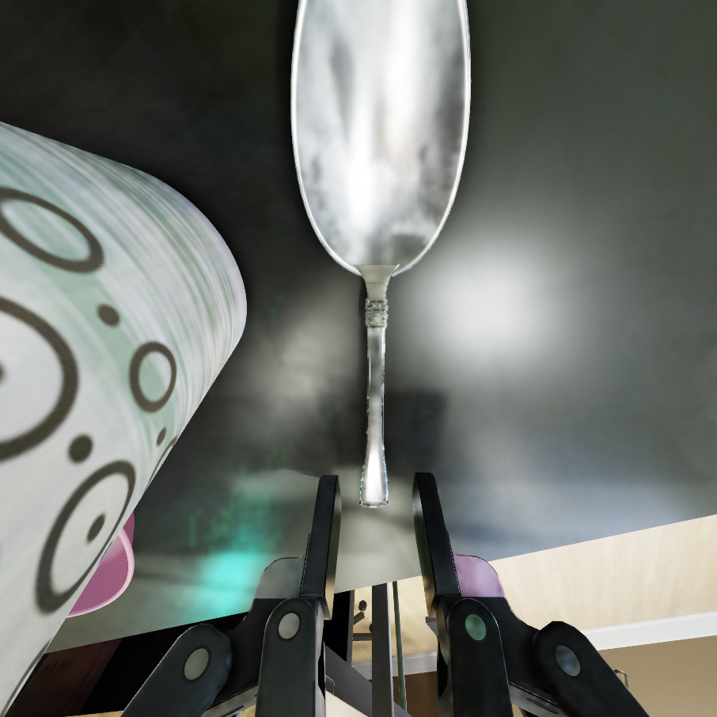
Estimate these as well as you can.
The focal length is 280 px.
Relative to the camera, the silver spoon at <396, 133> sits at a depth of 6.1 centimeters.
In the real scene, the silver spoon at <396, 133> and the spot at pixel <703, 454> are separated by 16.8 centimeters, point to point.
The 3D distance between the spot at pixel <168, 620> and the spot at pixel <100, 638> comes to 7.5 centimeters.
